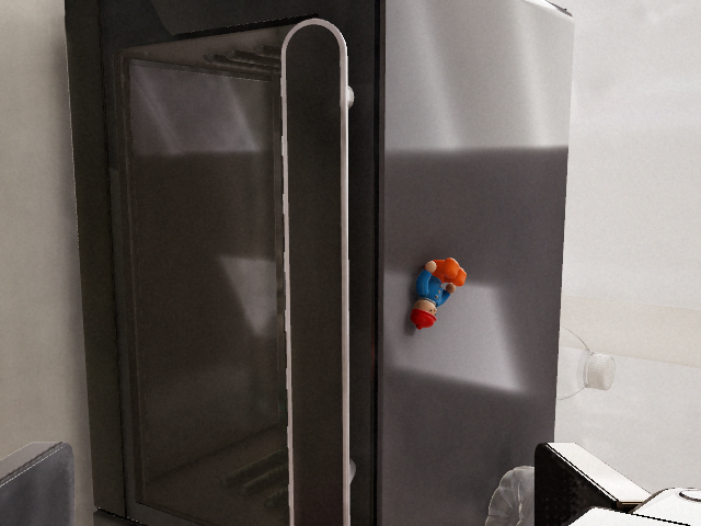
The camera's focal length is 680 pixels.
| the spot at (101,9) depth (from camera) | 33.3 centimeters |
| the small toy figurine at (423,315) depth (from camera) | 28.9 centimeters |
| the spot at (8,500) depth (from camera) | 9.8 centimeters |
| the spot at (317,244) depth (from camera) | 24.5 centimeters |
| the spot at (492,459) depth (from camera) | 37.6 centimeters |
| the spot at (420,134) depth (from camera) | 28.8 centimeters |
